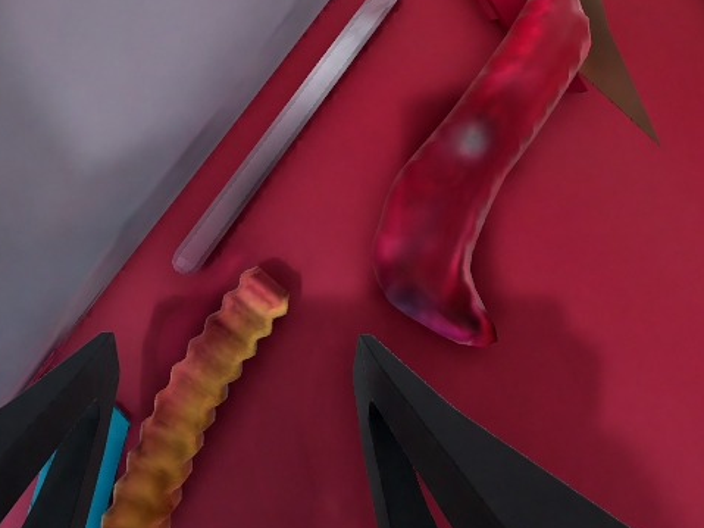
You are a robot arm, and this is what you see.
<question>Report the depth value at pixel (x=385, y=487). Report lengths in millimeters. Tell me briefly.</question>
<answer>About 98 millimetres from the camera.</answer>
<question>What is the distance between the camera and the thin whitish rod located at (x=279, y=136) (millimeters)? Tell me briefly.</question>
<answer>Maybe 124 millimetres.</answer>
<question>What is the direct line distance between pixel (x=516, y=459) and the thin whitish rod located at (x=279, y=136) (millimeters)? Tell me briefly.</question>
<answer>Estimated: 93 millimetres.</answer>
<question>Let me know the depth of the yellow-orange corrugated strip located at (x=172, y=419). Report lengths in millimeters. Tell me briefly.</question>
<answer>Looks like 106 millimetres.</answer>
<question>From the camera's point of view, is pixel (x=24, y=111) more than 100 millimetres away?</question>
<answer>No.</answer>
